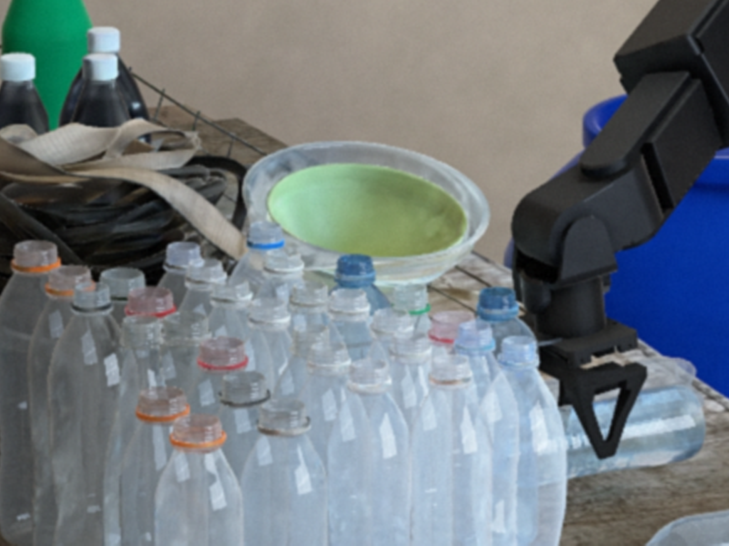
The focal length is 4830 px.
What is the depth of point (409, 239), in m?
4.09
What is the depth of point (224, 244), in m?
3.93
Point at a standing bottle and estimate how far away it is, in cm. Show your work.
Location: (368, 518)
Edges: (325, 451), (411, 451)
Size in the image = 411 - 325 = 86 px
Real size ≈ 6.0 cm
Depth = focal length · real size / size in the image = 4830 · 6.0 / 86 = 337.0 cm
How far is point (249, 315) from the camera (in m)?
3.57
